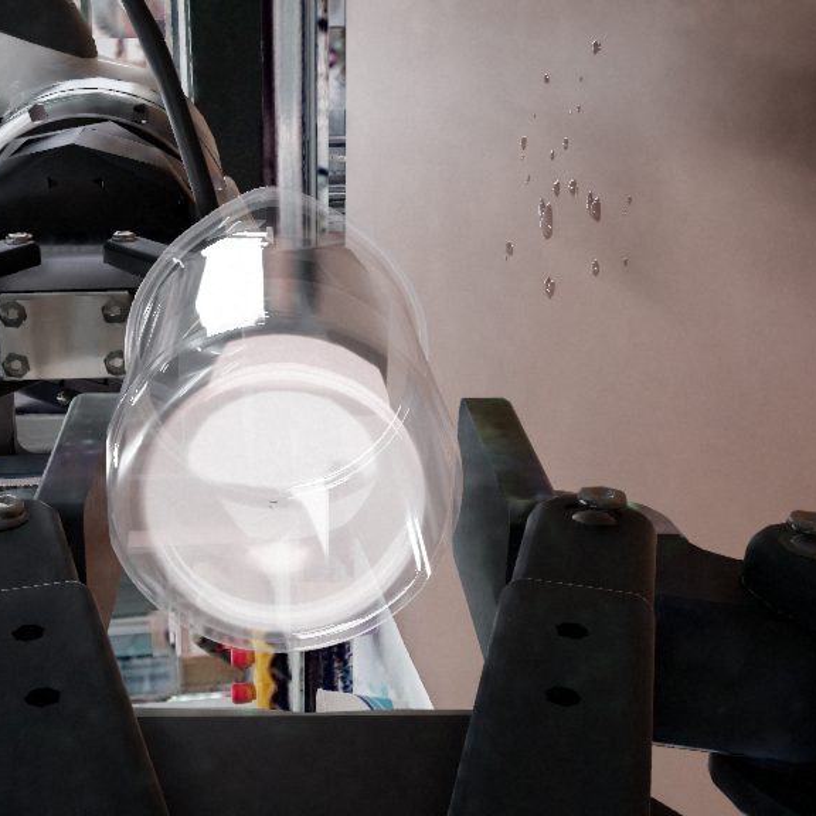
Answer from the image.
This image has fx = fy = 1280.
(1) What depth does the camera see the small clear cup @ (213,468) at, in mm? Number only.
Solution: 148
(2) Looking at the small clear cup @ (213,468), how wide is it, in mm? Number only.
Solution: 39
